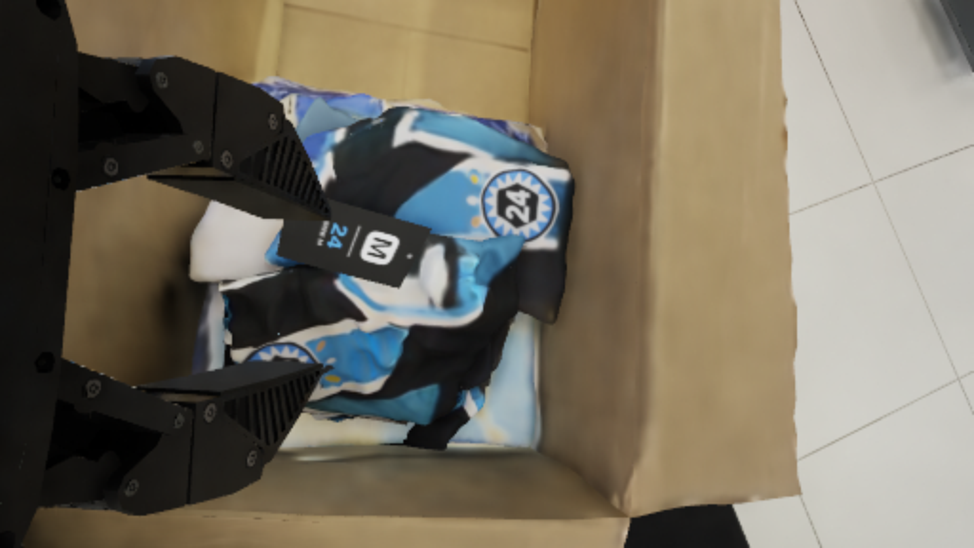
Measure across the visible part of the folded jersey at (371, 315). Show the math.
Actual size ≈ 21.1 cm
Edge pixels: (217, 286), (490, 338)
Apparent size = √((490 - 217)² + (338 - 286)²) = 278 px
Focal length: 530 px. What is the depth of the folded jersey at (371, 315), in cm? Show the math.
Depth = focal length · actual size / apparent size = 530 · 21.1 / 278 = 40.2 cm
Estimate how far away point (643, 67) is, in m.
0.34
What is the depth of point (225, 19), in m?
0.49
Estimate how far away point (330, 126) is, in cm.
46.1
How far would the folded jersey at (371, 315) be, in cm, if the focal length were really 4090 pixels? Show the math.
Depth = focal length · actual size / apparent size = 4090 · 21.1 / 278 = 310.4 cm
